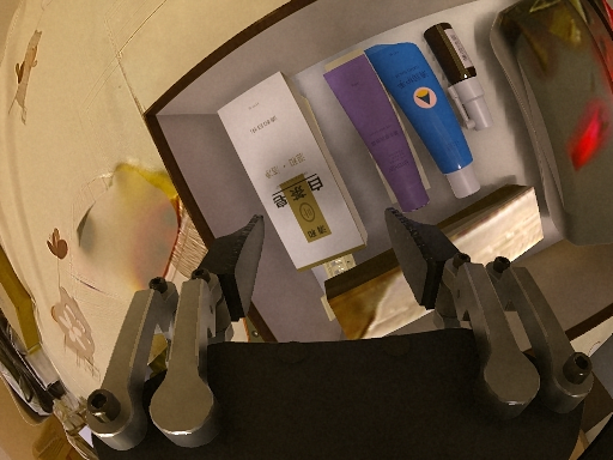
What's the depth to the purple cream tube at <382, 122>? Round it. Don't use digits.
eighteen centimetres
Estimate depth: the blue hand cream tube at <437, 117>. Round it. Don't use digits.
eighteen centimetres
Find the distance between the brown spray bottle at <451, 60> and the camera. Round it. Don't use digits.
sixteen centimetres
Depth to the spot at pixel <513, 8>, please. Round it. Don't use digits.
ten centimetres
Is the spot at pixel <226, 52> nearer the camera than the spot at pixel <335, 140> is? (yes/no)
yes
